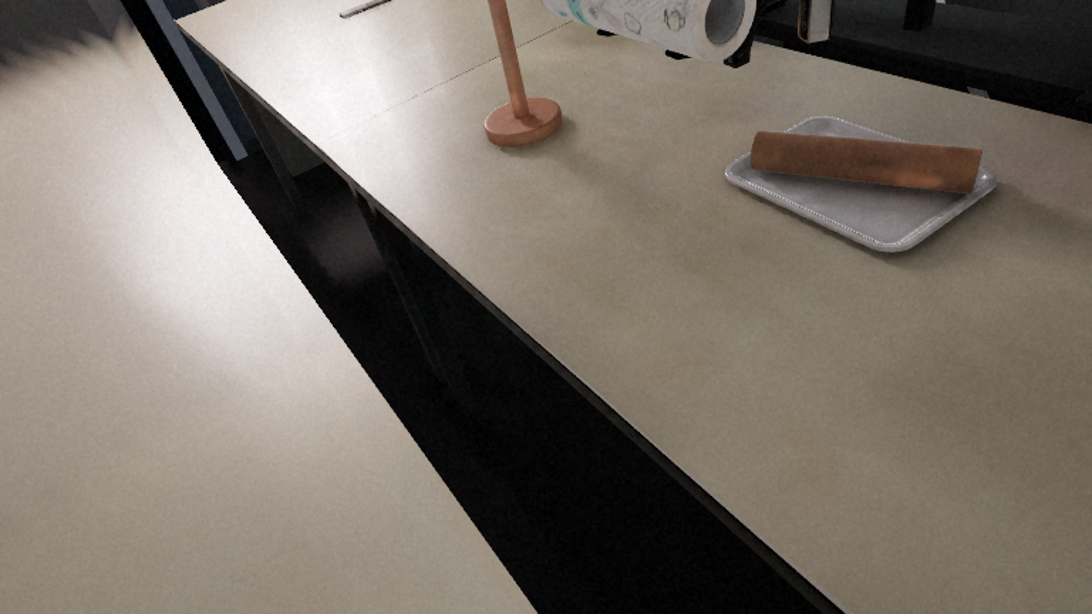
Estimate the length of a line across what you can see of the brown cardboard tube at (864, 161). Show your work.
True size ≈ 4.9 cm
Edges: (863, 181), (867, 139)
Apparent size = √((867 − 863)² + (181 − 139)²) = 42 px
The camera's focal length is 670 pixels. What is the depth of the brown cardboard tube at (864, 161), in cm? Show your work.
Depth = focal length × true size ÷ apparent size = 670 × 4.9 ÷ 42 = 78.2 cm
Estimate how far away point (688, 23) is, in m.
0.58
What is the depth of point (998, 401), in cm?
56.6
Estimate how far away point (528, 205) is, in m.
0.93
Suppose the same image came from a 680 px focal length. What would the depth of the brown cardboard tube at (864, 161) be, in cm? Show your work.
Depth = focal length × true size ÷ apparent size = 680 × 4.9 ÷ 42 = 79.3 cm
